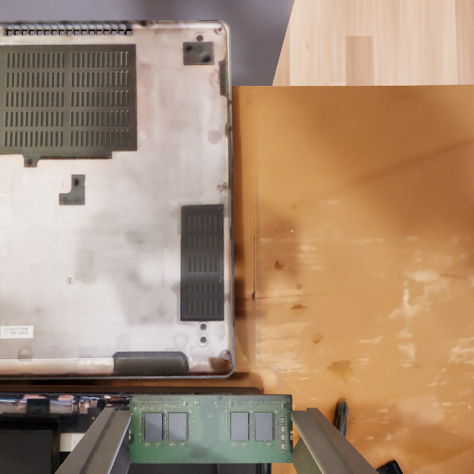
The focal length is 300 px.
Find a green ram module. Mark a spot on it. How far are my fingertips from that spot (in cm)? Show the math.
Where the fingertips would meet: at (210, 423), depth ≈ 14.0 cm
Green ram module: at (156, 415), depth ≈ 13.0 cm
Ahead = object depth - fingertip depth = 13.0 - 14.0 = -1.0 cm
Right of the fingertips ≈ -2.4 cm
Down from the fingertips ≈ -1.0 cm
Total distance = √(ahead² + right² + down²) = √((-1.0)² + (-2.4)² + (-1.0)²) = 2.8 cm
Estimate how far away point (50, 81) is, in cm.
21.9
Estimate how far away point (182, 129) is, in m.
0.217
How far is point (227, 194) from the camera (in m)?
0.214
